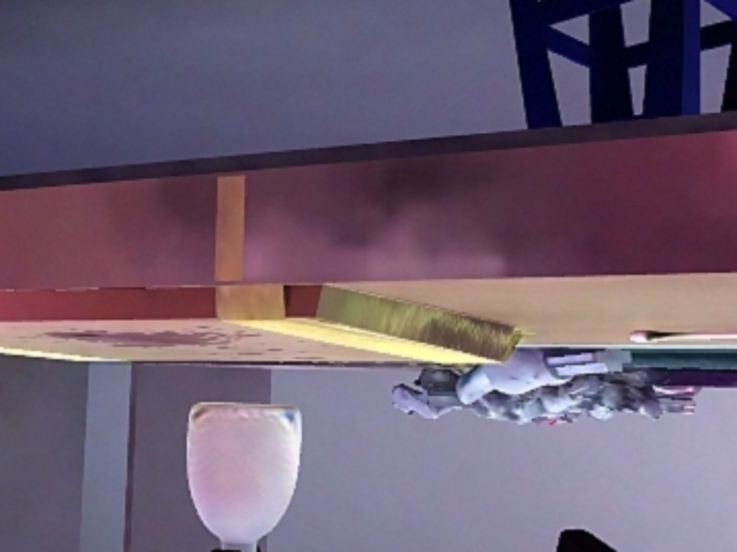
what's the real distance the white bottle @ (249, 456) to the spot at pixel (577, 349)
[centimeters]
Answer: Roughly 23.4 cm in a straight line.
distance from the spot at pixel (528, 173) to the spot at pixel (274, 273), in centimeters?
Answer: Roughly 5.6 cm.
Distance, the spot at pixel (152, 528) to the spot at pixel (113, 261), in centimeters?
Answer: Looks like 103.5 cm.
